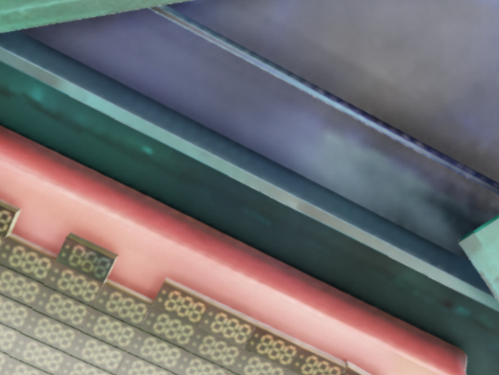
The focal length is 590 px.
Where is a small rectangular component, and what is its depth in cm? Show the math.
Position in the image: (228, 323)
Opposite edges: (205, 313), (251, 334)
Apparent size = √((251 − 205)² + (334 − 313)²) = 51 px
Real size ≈ 1.9 cm
Distance from the camera = focal length × real size / apparent size = 590 × 1.9 / 51 = 22.0 cm
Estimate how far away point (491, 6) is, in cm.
21.2
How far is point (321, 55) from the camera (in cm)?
21.6
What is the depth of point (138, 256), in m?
0.215
